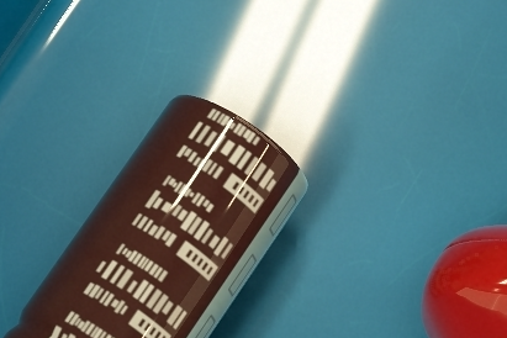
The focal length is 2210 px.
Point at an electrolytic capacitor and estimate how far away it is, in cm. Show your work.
Location: (131, 328)
Opposite edges: (85, 221), (223, 315)
Span in the image = sqrt((223 - 85)^2 + (315 - 221)^2) = 167 px
True span: about 3.2 cm
Depth = focal length * true span / span in the image = 2210 * 3.2 / 167 = 42.3 cm
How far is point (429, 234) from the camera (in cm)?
44.9
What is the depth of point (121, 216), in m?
0.42
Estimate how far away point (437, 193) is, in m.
0.45
